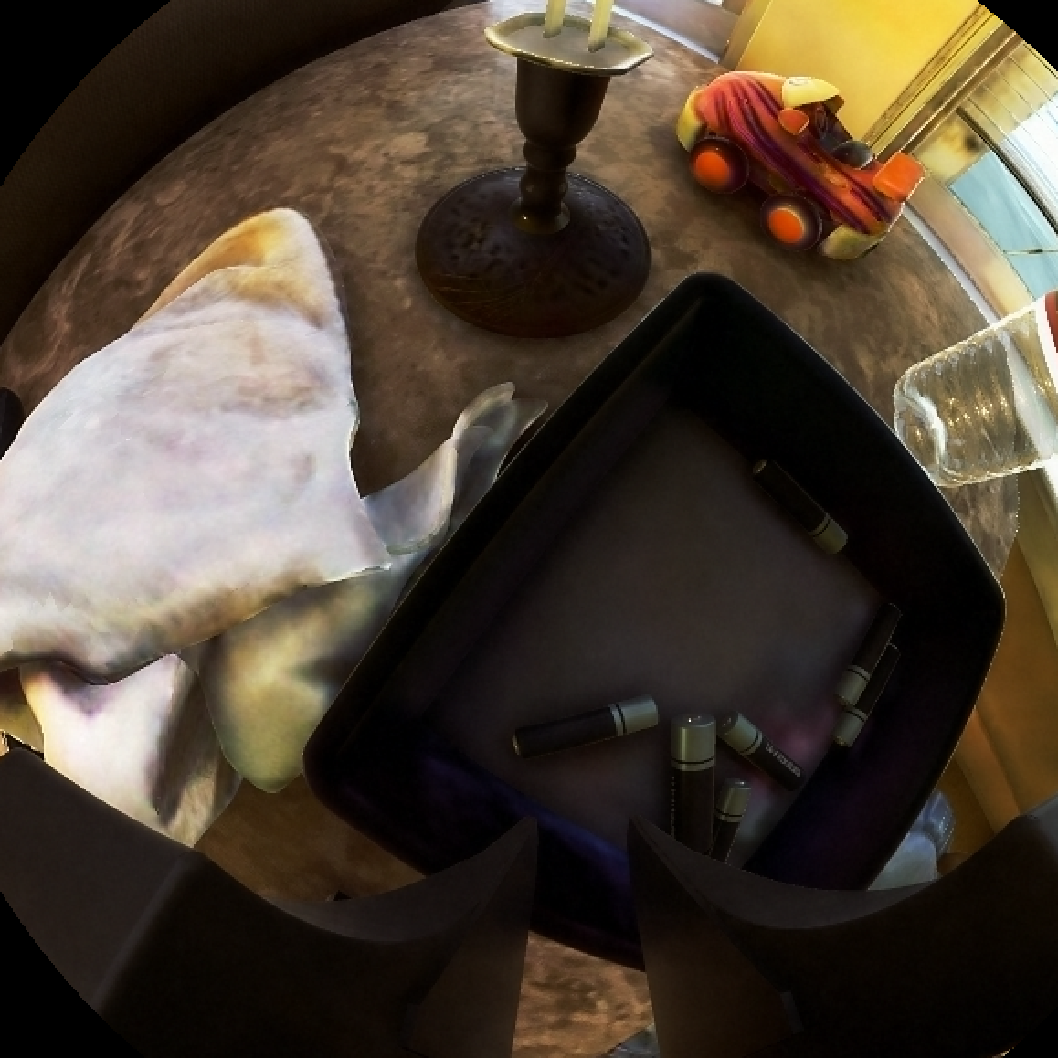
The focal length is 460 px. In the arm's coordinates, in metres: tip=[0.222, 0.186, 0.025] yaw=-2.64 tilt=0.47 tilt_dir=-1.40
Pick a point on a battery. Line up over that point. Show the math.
Battery: pixel (686, 764)
Where the gripper would land: (566, 783)
Offset right in the picture ≈ 0.035 m
Offset up in the picture ≈ 0.008 m
Picture right, in the arm's axes = (cos(yaw), sin(yaw)) = (cos(-2.64), sin(-2.64)) = (-0.877, -0.481)
Picture up, in the arm's axes = (-sin(yaw), cos(yaw)) = (0.481, -0.877)
Move = offset right × picture right + offset up × picture up = 0.035 × (-0.877, -0.481) + 0.008 × (0.481, -0.877) = (-0.027, -0.024) m
Target = tip + move = (0.222, 0.186) + (-0.027, -0.024) = (0.195, 0.162) m
Length of the move = √((-0.027)² + (-0.024)²) = 0.036 m
Already lined up (within 0.02 m)? 0.036 ≥ 0.02, so no
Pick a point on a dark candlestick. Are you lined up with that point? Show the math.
Dark candlestick: pixel (485, 245)
Where the gripper would land: (566, 783)
Offset right in the picture ≈ -0.030 m
Offset up in the picture ≈ 0.183 m
Picture right, in the arm's axes = (cos(yaw), sin(yaw)) = (cos(-2.64), sin(-2.64)) = (-0.877, -0.481)
Picture up, in the arm's axes = (-sin(yaw), cos(yaw)) = (0.481, -0.877)
Move = offset right × picture right + offset up × picture up = -0.030 × (-0.877, -0.481) + 0.183 × (0.481, -0.877) = (0.114, -0.146) m
Target = tip + move = (0.222, 0.186) + (0.114, -0.146) = (0.336, 0.040) m
Length of the move = √(0.114² + (-0.146)²) = 0.185 m
Lined up (within 0.02 m)? 0.185 ≥ 0.02, so no
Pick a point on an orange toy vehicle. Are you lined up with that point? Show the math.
Orange toy vehicle: pixel (806, 137)
Where the gripper would land: (566, 783)
Offset right in the picture ≈ 0.099 m
Offset up in the picture ≈ 0.251 m
Picture right, in the arm's axes = (cos(yaw), sin(yaw)) = (cos(-2.64), sin(-2.64)) = (-0.877, -0.481)
Picture up, in the arm's axes = (-sin(yaw), cos(yaw)) = (0.481, -0.877)
Move = offset right × picture right + offset up × picture up = 0.099 × (-0.877, -0.481) + 0.251 × (0.481, -0.877) = (0.034, -0.268) m
Target = tip + move = (0.222, 0.186) + (0.034, -0.268) = (0.256, -0.082) m
Length of the move = √(0.034² + (-0.268)²) = 0.270 m
Lined up (within 0.02 m)? 0.270 ≥ 0.02, so no
